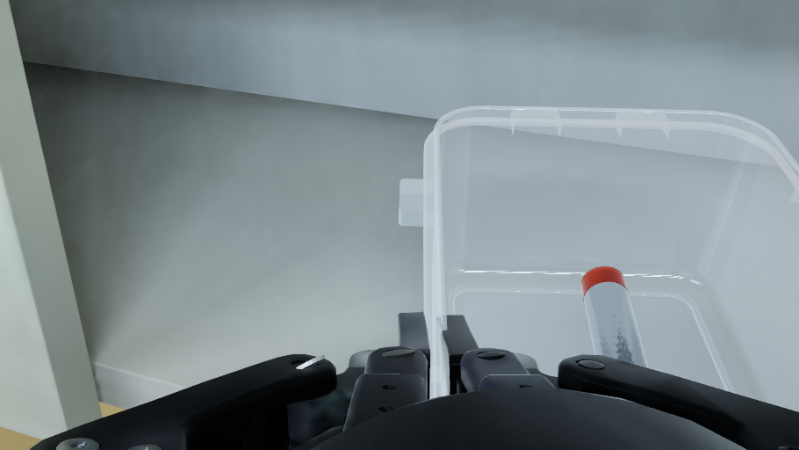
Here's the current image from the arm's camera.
the red silver marker at (611, 330) lateral displacement relative to the gripper ... 65 mm to the right
viewer distance to the red silver marker at (611, 330) ... 260 mm
